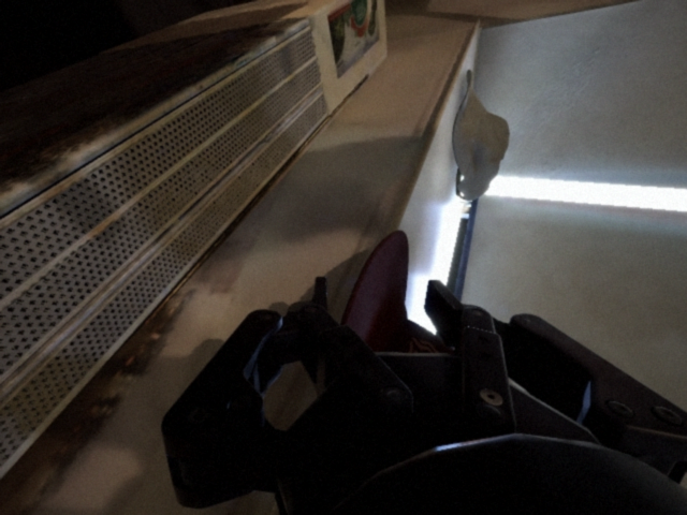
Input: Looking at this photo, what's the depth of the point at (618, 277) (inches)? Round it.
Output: 23 inches
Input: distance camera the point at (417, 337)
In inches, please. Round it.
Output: 9 inches
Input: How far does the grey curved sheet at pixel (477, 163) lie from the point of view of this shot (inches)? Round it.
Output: 21 inches
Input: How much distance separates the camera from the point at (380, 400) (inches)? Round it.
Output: 3 inches
